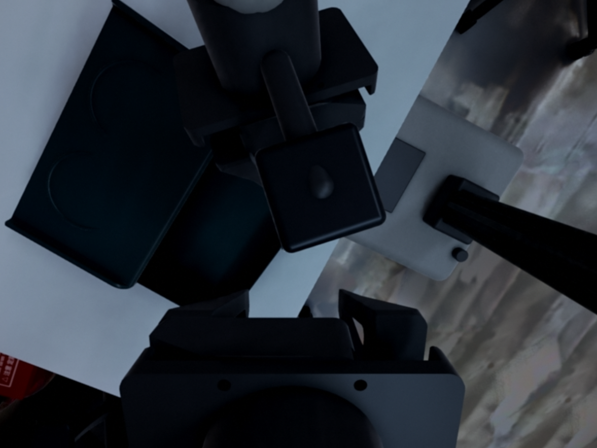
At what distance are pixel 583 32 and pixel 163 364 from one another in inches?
58.70

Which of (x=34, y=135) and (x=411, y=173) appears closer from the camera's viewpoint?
(x=34, y=135)

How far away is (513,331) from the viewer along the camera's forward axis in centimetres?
133.3

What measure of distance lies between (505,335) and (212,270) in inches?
54.28

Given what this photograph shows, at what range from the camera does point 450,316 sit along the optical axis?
131.1 centimetres

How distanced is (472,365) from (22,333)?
1507mm

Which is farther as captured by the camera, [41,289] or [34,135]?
[41,289]

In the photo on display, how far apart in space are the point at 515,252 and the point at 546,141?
779 millimetres

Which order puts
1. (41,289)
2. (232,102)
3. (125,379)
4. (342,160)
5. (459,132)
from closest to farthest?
(125,379) < (342,160) < (232,102) < (41,289) < (459,132)

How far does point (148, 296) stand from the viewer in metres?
0.434

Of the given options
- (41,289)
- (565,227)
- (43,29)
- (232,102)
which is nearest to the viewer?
(232,102)

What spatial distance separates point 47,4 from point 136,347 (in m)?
0.425

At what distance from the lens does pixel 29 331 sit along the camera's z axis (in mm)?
446

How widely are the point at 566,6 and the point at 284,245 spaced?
55.68 inches

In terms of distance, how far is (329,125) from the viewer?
180 mm

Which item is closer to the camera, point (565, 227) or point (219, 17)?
point (219, 17)

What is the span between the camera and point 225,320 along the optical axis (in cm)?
12.0

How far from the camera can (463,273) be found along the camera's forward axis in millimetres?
1260

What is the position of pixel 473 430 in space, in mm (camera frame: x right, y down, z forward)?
(773, 911, 1467)

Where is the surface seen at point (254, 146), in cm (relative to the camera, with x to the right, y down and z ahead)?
(-2.4, -4.2, 17.6)

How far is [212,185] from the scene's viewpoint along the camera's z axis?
0.390 metres

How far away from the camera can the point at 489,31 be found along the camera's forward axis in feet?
3.389

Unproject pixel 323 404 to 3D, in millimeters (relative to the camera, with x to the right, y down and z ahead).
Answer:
(7, 50, 92)
